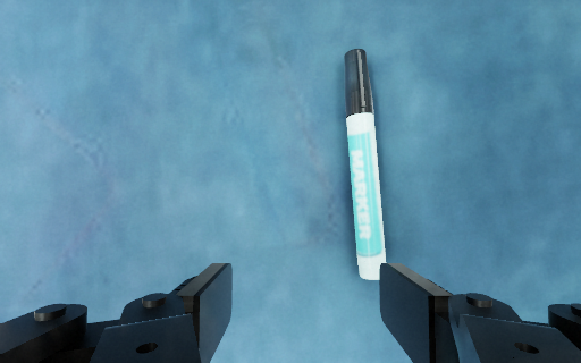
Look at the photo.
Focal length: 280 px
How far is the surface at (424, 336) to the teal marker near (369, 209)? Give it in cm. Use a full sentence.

In the real scene, the surface at (424, 336) and the teal marker near (369, 209) are separated by 10 cm, point to point.

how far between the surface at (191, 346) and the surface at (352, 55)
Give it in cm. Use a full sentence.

The direct distance between the surface at (191, 346) and the surface at (352, 55) works out to 18 cm.

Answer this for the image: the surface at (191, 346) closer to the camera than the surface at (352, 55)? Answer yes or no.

yes

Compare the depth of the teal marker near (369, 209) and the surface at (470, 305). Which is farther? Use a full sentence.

Comparing the teal marker near (369, 209) with the surface at (470, 305), the object at greater depth is the teal marker near (369, 209).

